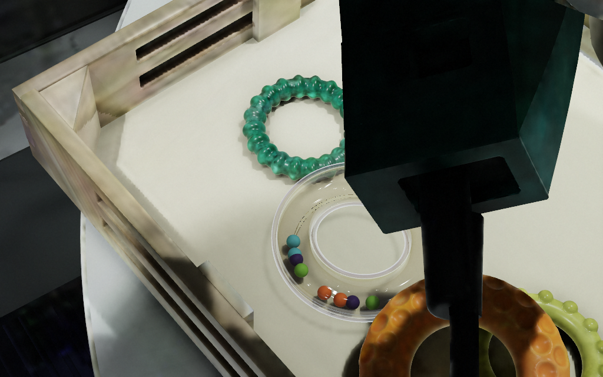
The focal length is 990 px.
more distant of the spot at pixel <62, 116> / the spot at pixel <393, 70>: spot at pixel <62, 116>
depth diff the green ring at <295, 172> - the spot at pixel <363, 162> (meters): 0.298
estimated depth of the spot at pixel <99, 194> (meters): 0.436
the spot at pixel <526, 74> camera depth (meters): 0.190
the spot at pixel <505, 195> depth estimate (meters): 0.196
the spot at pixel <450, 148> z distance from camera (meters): 0.186
